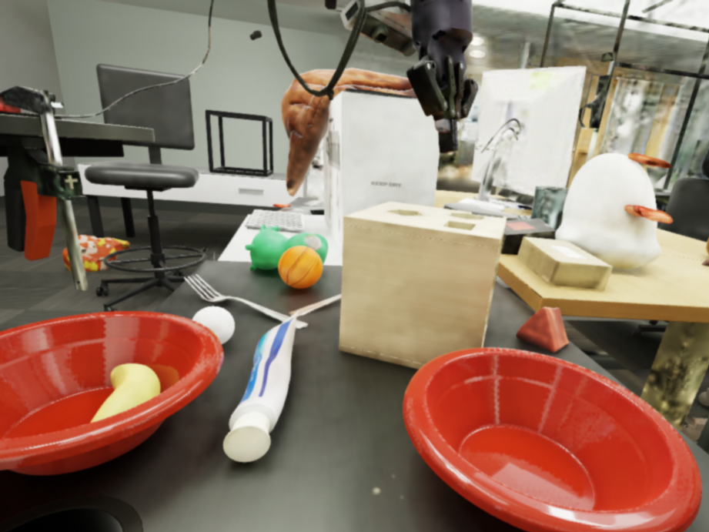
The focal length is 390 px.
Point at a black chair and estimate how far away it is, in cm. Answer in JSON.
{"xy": [164, 175], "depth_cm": 189.0}
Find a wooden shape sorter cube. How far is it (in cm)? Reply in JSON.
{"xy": [443, 297], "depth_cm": 35.8}
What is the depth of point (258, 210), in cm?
162.9
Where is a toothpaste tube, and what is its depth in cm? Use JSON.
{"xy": [259, 387], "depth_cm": 28.9}
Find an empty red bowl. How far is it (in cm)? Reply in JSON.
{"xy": [563, 443], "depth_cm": 30.0}
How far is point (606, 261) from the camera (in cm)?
72.0
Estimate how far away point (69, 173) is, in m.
0.474
